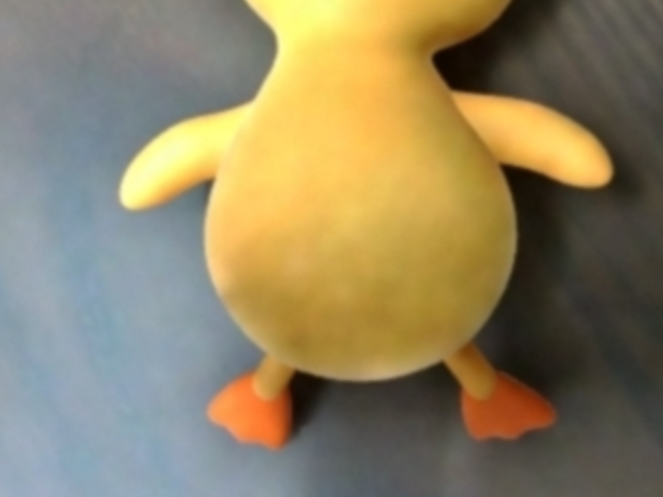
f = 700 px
**Question:** I want to know how far the spot at (562,415) is from the camera. Answer in cm. Leave out the unit.
**Answer:** 13.0

**Question:** I want to know how far the spot at (661,215) is from the camera. Answer in cm. Leave out the unit.
**Answer:** 13.2

**Question:** I want to know how far the yellow duck toy at (366,204) is from the camera. Answer in cm. Leave out the unit.
**Answer:** 8.7

